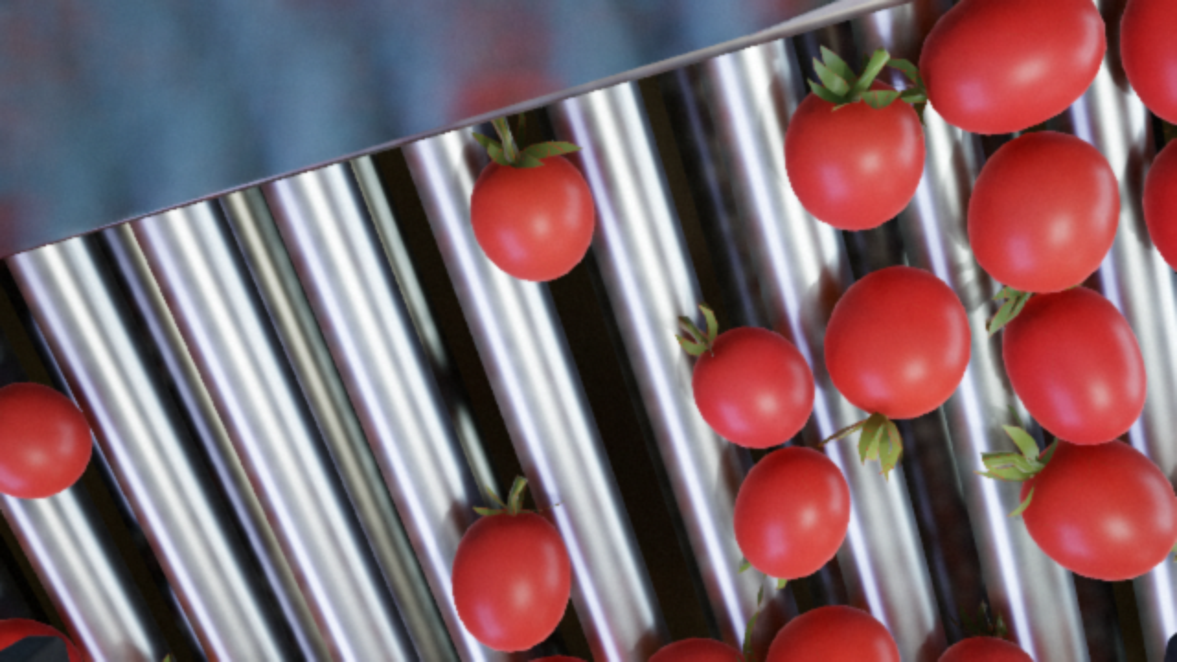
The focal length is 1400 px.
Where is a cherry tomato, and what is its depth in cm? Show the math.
Position in the image: (775, 502)
Opposite edges: (792, 447), (792, 579)
Span in pixels = 579 - 447 = 132 px
Actual span ≈ 2.8 cm
Depth = focal length * actual span / span in pixels = 1400 * 2.8 / 132 = 29.7 cm
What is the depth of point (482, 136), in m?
0.27
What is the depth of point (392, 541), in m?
0.40
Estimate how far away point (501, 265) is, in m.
0.27
